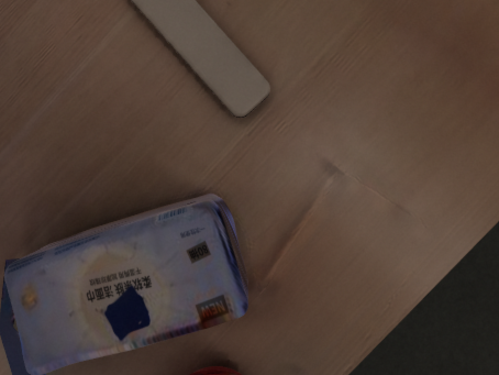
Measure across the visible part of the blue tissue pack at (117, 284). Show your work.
Real size ≈ 11.2 cm
Edges: (96, 226), (141, 347)
Size in the image = sqrt((141 - 96)^2 + (347 - 226)^2) = 129 px
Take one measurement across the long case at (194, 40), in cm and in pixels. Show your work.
Real size ≈ 4.6 cm
Edges: (179, 55), (215, 23)
Size in the image = sqrt((215 - 179)^2 + (55 - 23)^2) = 48 px
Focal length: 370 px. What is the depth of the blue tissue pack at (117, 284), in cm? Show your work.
Distance from the camera = focal length * real size / size in the image = 370 * 11.2 / 129 = 32.1 cm
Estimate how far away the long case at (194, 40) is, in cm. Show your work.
Distance from the camera = focal length * real size / size in the image = 370 * 4.6 / 48 = 35.5 cm
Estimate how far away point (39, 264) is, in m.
0.302
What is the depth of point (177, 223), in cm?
29.9
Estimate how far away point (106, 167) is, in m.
0.378
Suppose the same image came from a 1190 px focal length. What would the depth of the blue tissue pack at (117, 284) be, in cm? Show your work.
Distance from the camera = focal length * real size / size in the image = 1190 * 11.2 / 129 = 103.3 cm
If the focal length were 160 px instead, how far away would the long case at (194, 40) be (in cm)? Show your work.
Distance from the camera = focal length * real size / size in the image = 160 * 4.6 / 48 = 15.3 cm
